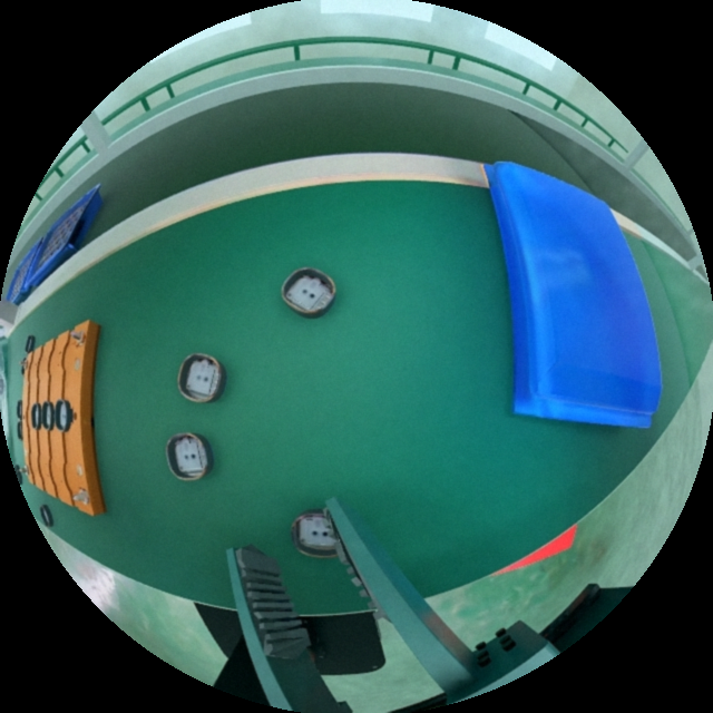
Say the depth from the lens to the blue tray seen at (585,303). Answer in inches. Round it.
Approximately 4 in.
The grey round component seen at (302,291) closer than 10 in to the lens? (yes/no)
Yes.
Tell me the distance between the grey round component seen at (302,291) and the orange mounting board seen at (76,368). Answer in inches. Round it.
Approximately 8 in.
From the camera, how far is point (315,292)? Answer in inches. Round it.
Approximately 5 in.
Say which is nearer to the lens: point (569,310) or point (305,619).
Point (569,310).
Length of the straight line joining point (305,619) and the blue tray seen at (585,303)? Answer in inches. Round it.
Approximately 27 in.
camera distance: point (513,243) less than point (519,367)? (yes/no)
No.
